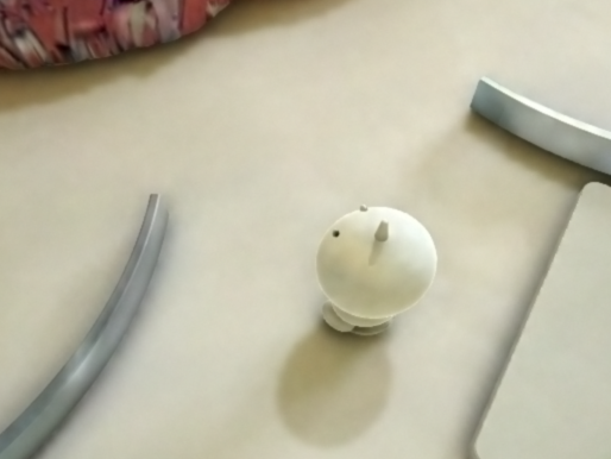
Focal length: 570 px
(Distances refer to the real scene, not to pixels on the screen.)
The estimated distance from the point at (19, 101) to the point at (269, 272) is 0.195 m.
The estimated depth of the point at (252, 293) from the camera is 0.274 m.
The distance between the lens and the point at (157, 450) is 0.234 m.
The distance separating the point at (606, 329) and the point at (171, 389) is roughly 0.194 m.
Out of the point at (269, 272) and the point at (19, 101), closest to the camera is the point at (269, 272).
Comparing the point at (271, 29) with the point at (171, 389), the nearer to the camera is the point at (171, 389).
From the viewpoint of this photo, the point at (606, 329) is 0.255 m away.
The point at (252, 293) and the point at (271, 29) are 0.188 m apart.
